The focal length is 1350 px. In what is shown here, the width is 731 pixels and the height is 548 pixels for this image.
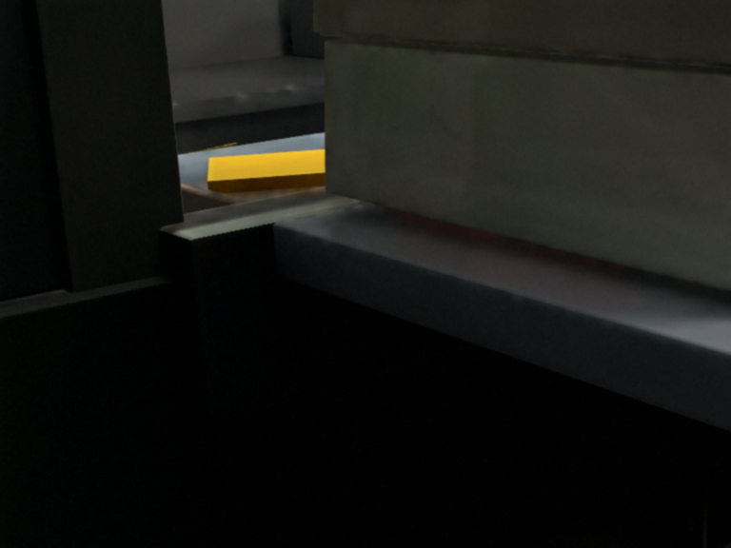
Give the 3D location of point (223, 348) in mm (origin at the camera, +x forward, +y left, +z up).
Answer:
(514, 54, -29)

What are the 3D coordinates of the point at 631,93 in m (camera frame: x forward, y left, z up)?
(0.389, -0.077, 0.052)

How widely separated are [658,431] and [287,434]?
0.222m

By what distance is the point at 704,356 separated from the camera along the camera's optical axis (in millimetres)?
341

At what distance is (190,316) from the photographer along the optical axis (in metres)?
0.510

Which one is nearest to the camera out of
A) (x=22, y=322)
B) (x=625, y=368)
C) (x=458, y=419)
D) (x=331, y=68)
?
(x=625, y=368)

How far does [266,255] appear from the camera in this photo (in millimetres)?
518

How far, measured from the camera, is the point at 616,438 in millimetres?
669

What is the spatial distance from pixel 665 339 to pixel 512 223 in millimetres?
102

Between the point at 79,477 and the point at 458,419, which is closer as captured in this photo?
the point at 79,477

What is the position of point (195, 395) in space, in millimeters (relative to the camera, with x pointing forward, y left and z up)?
(520, 66, -47)

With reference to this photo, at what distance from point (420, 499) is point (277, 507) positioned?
0.075 m

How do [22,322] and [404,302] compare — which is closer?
[404,302]

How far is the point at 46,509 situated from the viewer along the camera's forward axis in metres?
0.502

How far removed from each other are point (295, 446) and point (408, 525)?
0.250 feet

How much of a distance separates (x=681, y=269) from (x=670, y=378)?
0.148ft

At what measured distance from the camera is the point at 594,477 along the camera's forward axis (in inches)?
26.17

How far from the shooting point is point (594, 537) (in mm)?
672

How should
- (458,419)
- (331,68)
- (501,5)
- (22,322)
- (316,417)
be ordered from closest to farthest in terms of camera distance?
1. (501,5)
2. (22,322)
3. (331,68)
4. (316,417)
5. (458,419)

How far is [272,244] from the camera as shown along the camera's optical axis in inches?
20.40

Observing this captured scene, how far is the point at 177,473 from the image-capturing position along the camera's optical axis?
531 mm

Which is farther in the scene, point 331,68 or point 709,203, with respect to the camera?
point 331,68

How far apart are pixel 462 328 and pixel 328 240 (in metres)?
0.080
